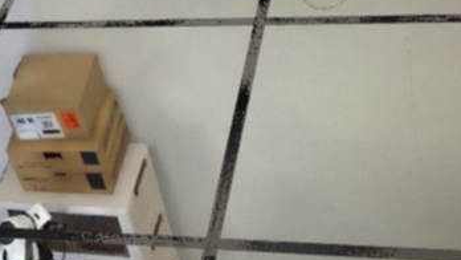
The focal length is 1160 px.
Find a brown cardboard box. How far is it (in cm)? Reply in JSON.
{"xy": [90, 162], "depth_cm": 365.7}
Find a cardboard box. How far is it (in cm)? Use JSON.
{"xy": [43, 110], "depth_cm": 360.9}
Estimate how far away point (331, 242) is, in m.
3.995
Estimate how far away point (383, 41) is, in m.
3.411
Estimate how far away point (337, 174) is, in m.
3.791
